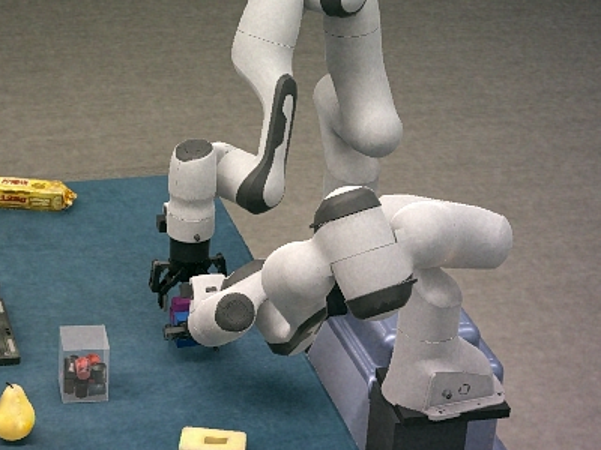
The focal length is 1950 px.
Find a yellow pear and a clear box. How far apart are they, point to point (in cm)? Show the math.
Yellow pear: pixel (9, 420), depth ~ 334.7 cm
Clear box: pixel (83, 372), depth ~ 346.9 cm
Offset across the image ~ 14.0 cm
Depth offset = 346.9 - 334.7 = 12.2 cm
Total distance = sqrt(offset across the image**2 + depth offset**2) = sqrt(14.0**2 + 12.2**2) = 18.6 cm
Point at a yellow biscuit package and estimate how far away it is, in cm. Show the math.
Pixel: (8, 198)
Edges: (21, 209), (23, 178)
Size in the image = sqrt((23 - 21)**2 + (209 - 178)**2) = 31 px
True size ~ 6.8 cm
Distance from the camera = focal length * true size / size in the image = 1950 * 6.8 / 31 = 427.7 cm
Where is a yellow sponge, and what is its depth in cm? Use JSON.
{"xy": [229, 447], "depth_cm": 334.1}
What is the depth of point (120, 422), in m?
3.448
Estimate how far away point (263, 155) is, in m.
3.545
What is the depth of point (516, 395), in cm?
503.0
